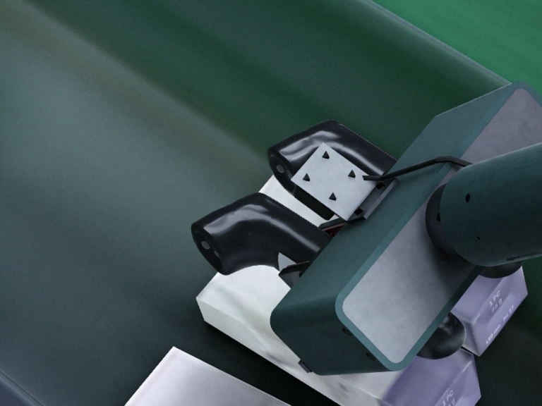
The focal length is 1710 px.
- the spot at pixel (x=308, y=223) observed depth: 91.1 cm
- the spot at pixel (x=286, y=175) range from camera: 98.5 cm
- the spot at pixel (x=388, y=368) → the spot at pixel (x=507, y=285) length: 22.5 cm
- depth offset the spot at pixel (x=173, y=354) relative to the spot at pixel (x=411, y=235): 19.6 cm
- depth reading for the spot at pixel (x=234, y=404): 93.4 cm
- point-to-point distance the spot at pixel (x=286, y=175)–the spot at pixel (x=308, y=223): 8.0 cm
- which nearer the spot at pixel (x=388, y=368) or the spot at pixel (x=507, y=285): the spot at pixel (x=388, y=368)
